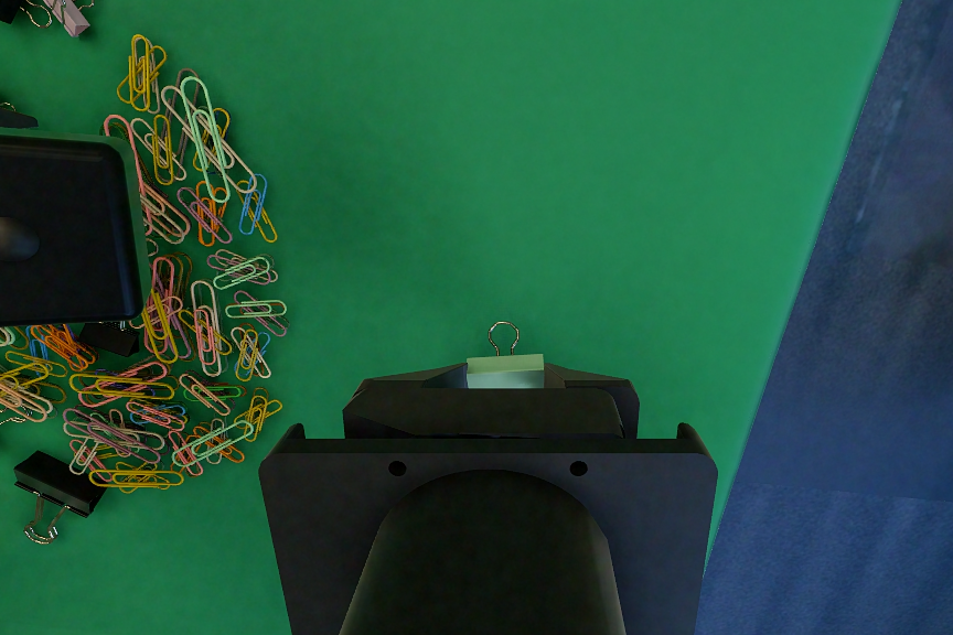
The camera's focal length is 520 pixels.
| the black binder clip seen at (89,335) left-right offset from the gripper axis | left: 190 mm |
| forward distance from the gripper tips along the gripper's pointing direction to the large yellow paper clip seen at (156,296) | 18 mm |
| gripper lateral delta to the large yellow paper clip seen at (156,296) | left: 152 mm |
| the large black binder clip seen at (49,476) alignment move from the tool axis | left: 229 mm; down: 65 mm |
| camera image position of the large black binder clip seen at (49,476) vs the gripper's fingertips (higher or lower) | lower |
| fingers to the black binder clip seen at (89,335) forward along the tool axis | 22 mm |
